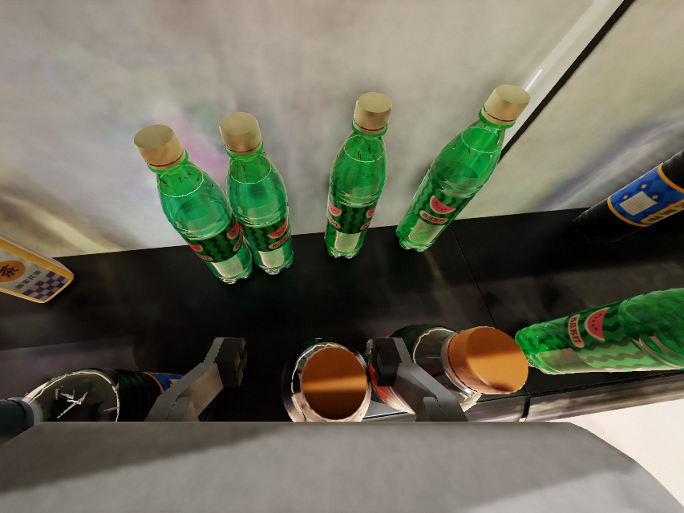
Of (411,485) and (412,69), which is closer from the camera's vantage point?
(411,485)

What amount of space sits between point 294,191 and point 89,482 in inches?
11.97

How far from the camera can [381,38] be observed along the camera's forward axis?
19.7 centimetres

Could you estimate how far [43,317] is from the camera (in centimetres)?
30.0

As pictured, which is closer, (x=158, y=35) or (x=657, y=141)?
(x=158, y=35)

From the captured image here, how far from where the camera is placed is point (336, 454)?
0.245 ft

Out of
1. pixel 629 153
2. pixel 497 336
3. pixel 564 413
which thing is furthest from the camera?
pixel 629 153

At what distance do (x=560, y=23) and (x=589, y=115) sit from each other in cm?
14.3

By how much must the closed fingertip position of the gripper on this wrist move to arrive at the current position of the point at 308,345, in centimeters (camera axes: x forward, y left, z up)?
(2.5, 0.4, -1.0)

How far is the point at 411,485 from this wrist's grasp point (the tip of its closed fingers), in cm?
7.5

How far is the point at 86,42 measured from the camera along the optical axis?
152 mm

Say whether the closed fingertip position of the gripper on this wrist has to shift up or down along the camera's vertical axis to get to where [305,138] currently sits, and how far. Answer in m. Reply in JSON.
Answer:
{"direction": "up", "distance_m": 0.174}

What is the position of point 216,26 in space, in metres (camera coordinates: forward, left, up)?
(0.164, 0.091, 0.163)

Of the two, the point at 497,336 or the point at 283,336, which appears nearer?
the point at 497,336

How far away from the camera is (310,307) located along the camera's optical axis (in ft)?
1.186

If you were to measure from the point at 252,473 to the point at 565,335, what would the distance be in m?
0.351

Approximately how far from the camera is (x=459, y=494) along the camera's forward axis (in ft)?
0.233

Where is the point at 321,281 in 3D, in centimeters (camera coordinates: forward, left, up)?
(38.3, 3.7, -3.9)

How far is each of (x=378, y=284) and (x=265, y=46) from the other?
1.030 feet

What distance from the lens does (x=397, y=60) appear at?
0.704ft

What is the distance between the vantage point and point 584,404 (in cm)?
36.9

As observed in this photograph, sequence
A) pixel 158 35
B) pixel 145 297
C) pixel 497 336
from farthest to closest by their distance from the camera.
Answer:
pixel 145 297
pixel 158 35
pixel 497 336

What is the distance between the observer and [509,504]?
7.1 centimetres

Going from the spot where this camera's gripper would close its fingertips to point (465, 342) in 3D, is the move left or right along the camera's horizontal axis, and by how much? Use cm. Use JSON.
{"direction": "right", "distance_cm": 7.7}

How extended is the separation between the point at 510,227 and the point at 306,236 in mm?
362

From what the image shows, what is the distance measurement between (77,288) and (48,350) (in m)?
0.089

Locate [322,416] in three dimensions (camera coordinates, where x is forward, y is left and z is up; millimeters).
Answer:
(101, 10, -66)
